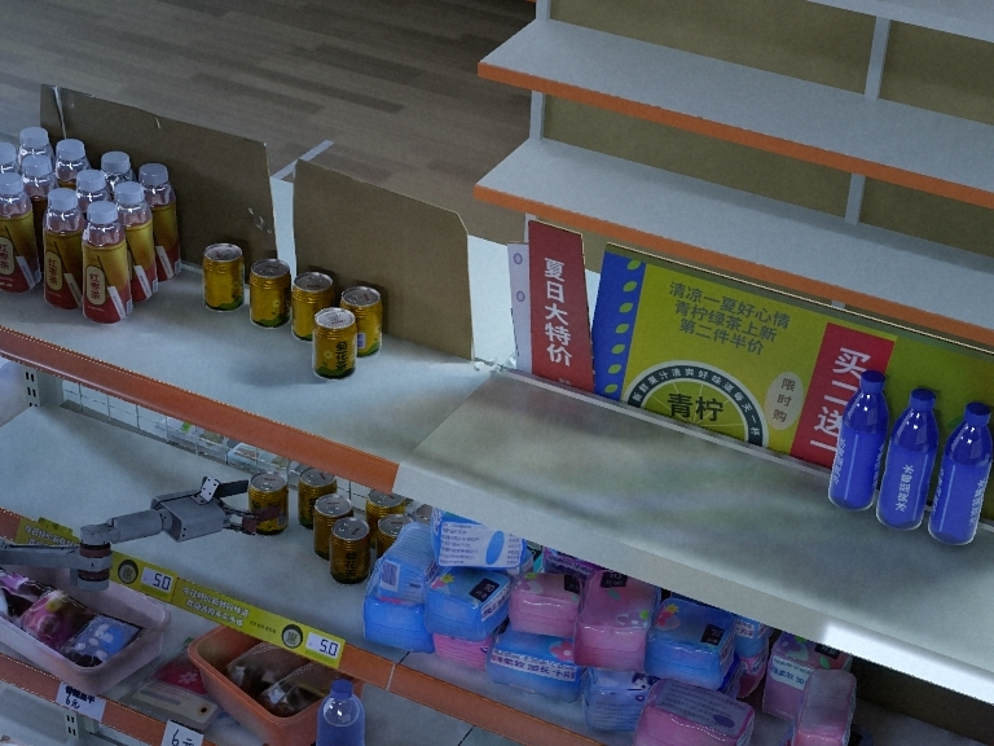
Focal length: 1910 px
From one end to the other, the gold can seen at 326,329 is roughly 0.3 ft.
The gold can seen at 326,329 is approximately 0.2 ft in width.
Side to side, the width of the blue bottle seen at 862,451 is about 0.2 ft.
